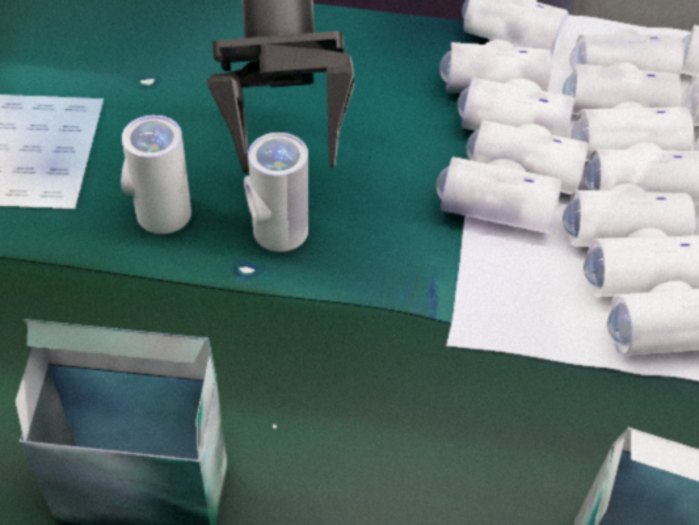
Query: Tell me if the white cylinder at [481, 188] is nearer to the camera than 200 centimetres.
[A] Yes
[B] No
Result: A
Query: Tell me if the surface at [363, 357] is nearer to the camera than 50 centimetres.
[A] No
[B] Yes
Result: A
Query: Tell me if the upright carton at [100, 424] is nearer to the camera than 30 centimetres.
[A] Yes
[B] No
Result: B
Query: Tell me if the surface at [139, 444] is nearer to the camera than 32 centimetres.
[A] No
[B] Yes
Result: A
Query: Tell me if the surface at [173, 437] is nearer to the camera than 28 centimetres.
[A] Yes
[B] No
Result: B
Query: Tell me if the surface at [399, 368] is nearer to the camera than 50 centimetres.
[A] Yes
[B] No
Result: B
